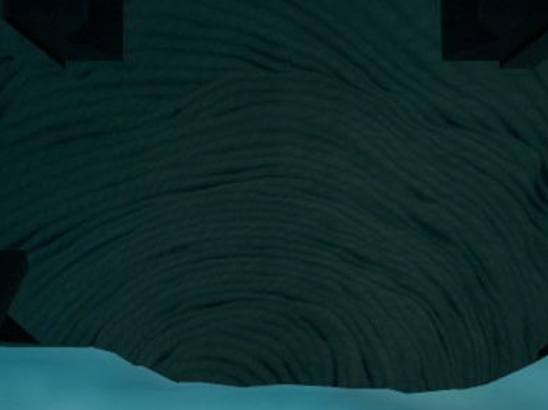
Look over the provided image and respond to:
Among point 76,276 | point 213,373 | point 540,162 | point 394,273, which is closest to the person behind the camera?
point 540,162

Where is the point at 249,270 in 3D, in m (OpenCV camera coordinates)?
(-0.007, 0.019, 0.204)

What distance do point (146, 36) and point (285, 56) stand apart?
1.24 inches

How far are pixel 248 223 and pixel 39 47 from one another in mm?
113

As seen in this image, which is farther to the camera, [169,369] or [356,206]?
[169,369]

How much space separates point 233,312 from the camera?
21.4 centimetres

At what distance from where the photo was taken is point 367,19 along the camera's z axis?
0.421ft

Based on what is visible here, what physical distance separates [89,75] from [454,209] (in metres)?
0.086

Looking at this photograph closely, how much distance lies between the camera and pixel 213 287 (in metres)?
0.205

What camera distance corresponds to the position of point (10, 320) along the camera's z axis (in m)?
0.089

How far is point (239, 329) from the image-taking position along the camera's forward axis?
0.218m

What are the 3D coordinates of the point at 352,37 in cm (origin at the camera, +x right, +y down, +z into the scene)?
(1.5, -3.2, 13.3)

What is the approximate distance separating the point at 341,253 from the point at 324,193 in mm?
26

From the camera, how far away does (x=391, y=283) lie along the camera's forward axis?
199 millimetres

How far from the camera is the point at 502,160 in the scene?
5.49 inches

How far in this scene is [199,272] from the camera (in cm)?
19.8

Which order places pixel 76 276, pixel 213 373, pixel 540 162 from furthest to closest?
pixel 213 373
pixel 76 276
pixel 540 162

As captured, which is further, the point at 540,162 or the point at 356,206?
the point at 356,206

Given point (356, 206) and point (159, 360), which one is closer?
point (356, 206)

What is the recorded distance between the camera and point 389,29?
127 millimetres

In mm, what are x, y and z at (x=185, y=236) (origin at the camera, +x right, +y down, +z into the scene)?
(-23, 8, 185)

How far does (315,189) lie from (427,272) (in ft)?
0.122
